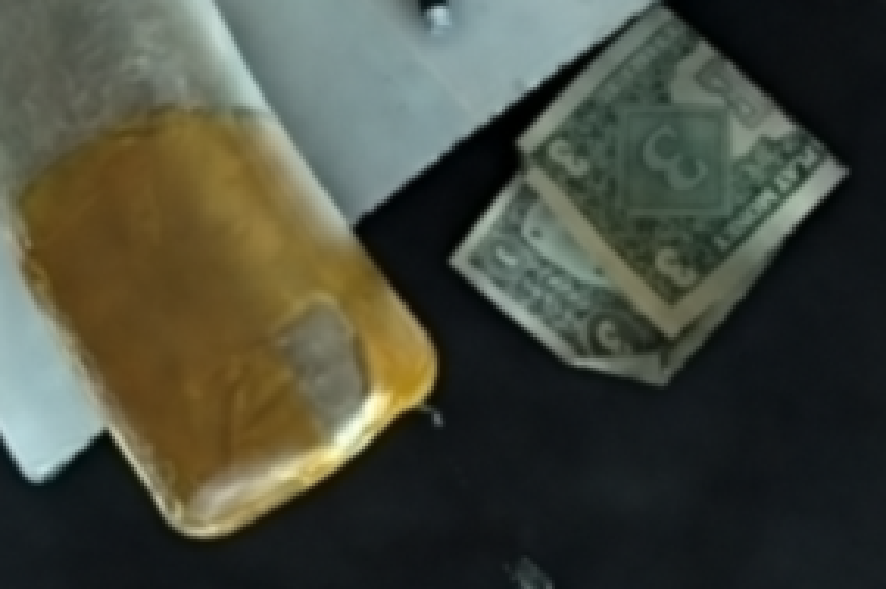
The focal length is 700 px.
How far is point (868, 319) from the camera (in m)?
0.179
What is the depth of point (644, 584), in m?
0.191
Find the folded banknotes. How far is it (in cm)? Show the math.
Position in the image: (631, 213)
Edge pixels: (531, 333), (750, 78)
Apparent size = √((750 − 531)² + (333 − 78)²) = 336 px
Physical size ≈ 8.9 cm
Depth = focal length × physical size / apparent size = 700 × 8.9 / 336 = 18.5 cm
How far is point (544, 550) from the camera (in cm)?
18.8
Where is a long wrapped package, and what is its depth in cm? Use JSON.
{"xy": [129, 282], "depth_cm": 12.0}
